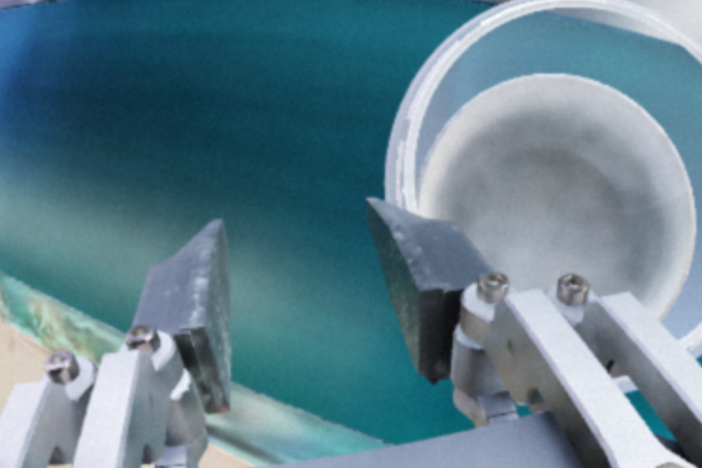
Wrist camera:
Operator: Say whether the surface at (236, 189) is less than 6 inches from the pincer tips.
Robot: no
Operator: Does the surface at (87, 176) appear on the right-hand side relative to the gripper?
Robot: no
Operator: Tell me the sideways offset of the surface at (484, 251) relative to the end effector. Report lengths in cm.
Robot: 14.8 centimeters to the right to line up with the surface at (484, 251).
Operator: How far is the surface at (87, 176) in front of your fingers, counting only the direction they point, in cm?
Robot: Approximately 37.1 centimeters.
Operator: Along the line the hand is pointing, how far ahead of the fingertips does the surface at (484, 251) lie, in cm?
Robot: About 16.4 centimeters.
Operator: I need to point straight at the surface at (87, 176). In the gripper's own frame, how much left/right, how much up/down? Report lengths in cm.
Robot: The sideways and vertical offset from the gripper's axis to the surface at (87, 176) is 18.4 centimeters to the left and 10.2 centimeters down.
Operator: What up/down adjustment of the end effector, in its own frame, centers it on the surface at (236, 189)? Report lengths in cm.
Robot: The TCP, moving up or down in the gripper's frame to center on the surface at (236, 189), needs to go 9.1 centimeters down.
